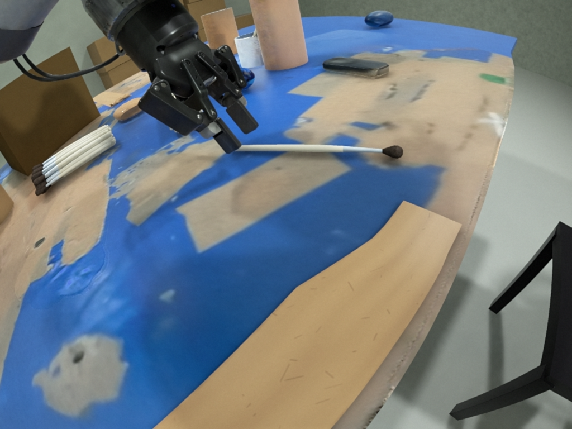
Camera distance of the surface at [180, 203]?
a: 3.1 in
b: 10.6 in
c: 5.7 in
b
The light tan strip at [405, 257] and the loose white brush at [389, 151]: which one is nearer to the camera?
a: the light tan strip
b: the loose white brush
a
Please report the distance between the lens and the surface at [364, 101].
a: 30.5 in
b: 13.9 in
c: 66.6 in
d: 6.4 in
b
